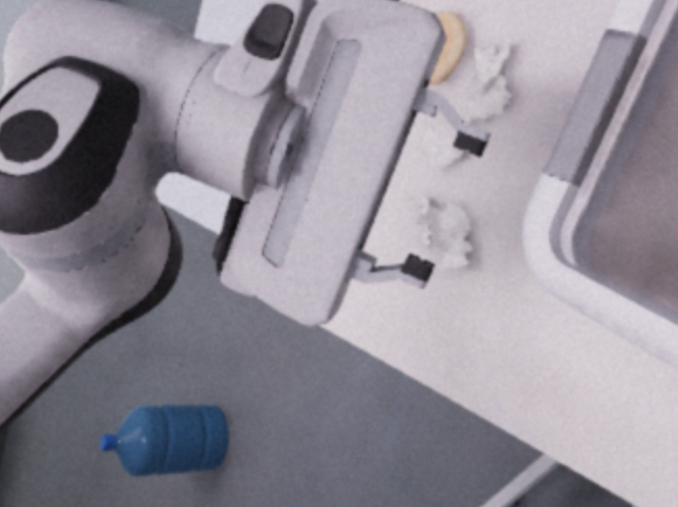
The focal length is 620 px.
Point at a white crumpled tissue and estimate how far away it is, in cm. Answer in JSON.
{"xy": [441, 223], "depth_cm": 81.9}
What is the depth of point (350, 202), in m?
0.369
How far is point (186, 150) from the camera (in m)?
0.368
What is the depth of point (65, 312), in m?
0.416
